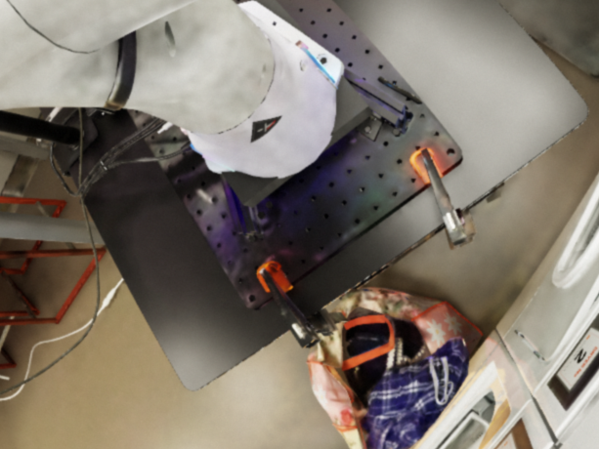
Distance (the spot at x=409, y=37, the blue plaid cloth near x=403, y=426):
1.00 metres
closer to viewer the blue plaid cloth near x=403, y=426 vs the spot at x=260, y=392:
the blue plaid cloth near x=403, y=426
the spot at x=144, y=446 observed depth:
1.85 metres
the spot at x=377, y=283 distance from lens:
1.63 metres
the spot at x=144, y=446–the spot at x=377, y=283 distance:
1.14 metres
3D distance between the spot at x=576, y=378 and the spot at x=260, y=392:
1.35 metres
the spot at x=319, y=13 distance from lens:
0.59 metres
